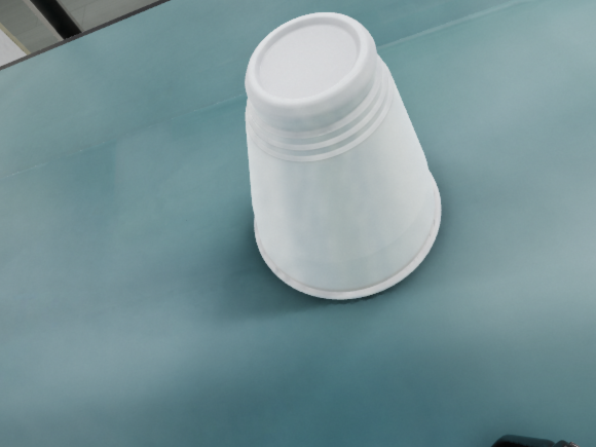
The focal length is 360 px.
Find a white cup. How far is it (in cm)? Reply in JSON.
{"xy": [382, 198], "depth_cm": 10.7}
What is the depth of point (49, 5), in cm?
26.7
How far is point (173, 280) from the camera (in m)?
0.17
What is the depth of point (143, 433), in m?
0.15
